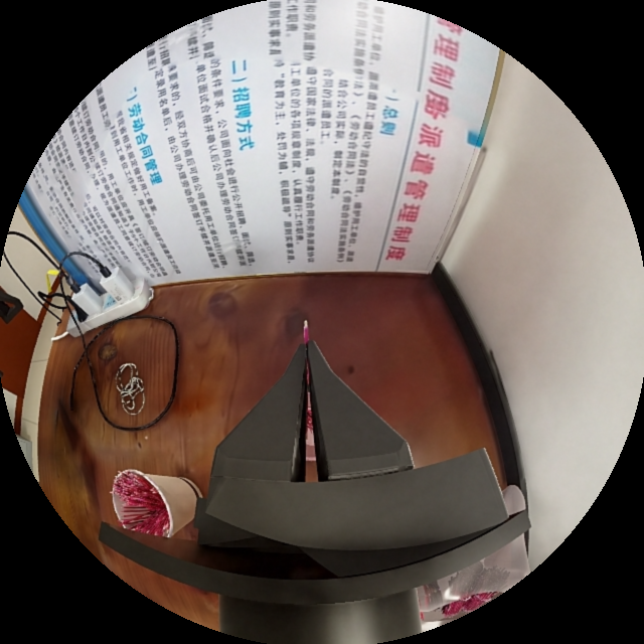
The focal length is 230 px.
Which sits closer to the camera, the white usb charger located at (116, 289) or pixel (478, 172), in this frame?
Pixel (478, 172)
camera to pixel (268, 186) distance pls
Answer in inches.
Approx. 8.2in
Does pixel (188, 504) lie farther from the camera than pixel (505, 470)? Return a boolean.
False
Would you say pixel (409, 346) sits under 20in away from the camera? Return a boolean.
True
